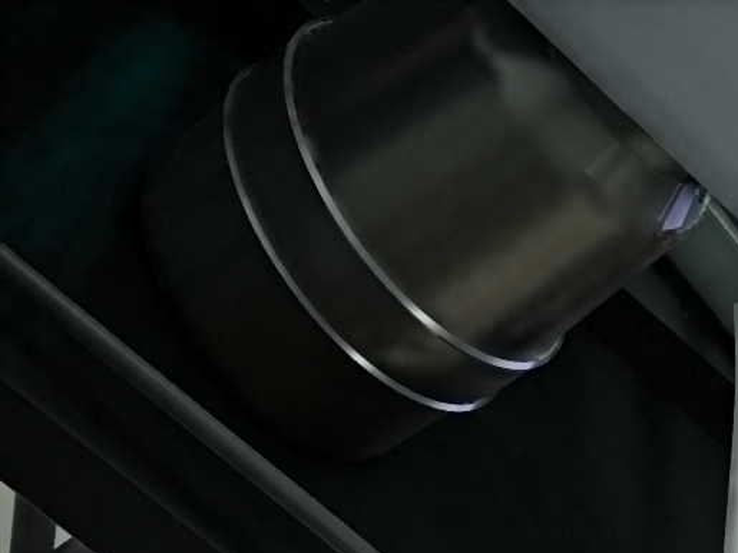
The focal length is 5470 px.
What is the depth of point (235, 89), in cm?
92.4
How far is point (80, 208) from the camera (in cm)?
91.4
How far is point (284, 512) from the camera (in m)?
0.916
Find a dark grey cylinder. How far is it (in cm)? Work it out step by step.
Location: (417, 198)
Edge pixels: (261, 61), (537, 366)
Span in the image = √((537 − 261)² + (366 − 61)²) = 411 px
True span ≈ 6.9 cm
Distance from the camera = focal length × true span / span in the image = 5470 × 6.9 / 411 = 91.8 cm
